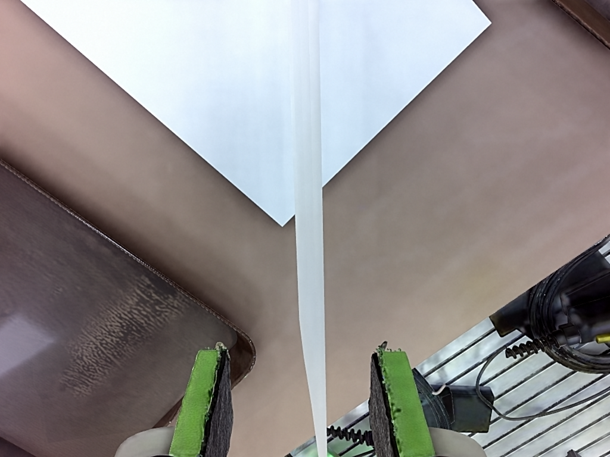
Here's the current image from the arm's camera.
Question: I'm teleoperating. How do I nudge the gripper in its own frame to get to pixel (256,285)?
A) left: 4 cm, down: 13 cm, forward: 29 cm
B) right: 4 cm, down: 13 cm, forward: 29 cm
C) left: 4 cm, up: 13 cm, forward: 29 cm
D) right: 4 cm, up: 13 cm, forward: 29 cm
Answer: A

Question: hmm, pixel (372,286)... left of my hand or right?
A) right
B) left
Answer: A

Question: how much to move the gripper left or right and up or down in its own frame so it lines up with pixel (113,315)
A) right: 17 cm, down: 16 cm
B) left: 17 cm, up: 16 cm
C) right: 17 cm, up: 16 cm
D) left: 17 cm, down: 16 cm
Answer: D

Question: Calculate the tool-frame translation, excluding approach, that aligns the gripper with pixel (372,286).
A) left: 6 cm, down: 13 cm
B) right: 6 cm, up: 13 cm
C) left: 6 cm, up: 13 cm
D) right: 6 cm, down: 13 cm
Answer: D

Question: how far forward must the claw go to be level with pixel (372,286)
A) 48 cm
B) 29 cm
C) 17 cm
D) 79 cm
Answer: B

